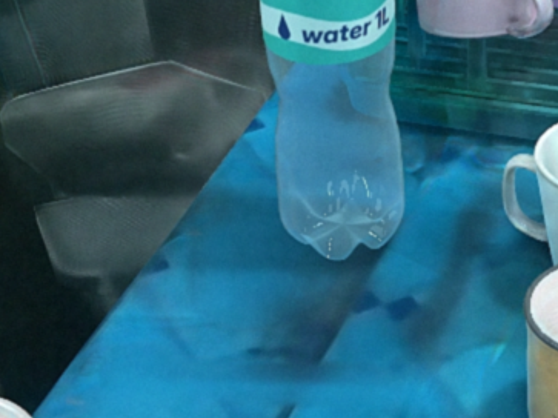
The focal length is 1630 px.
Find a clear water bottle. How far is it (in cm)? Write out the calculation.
Position in the image: (348, 16)
Edge pixels: (267, 59), (394, 53)
Size in the image = √((394 − 267)² + (59 − 53)²) = 127 px
True size ≈ 7.3 cm
Distance from the camera = focal length × true size / size in the image = 1630 × 7.3 / 127 = 93.7 cm
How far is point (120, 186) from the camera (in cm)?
157.9
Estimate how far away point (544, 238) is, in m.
0.988
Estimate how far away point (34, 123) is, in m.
1.619
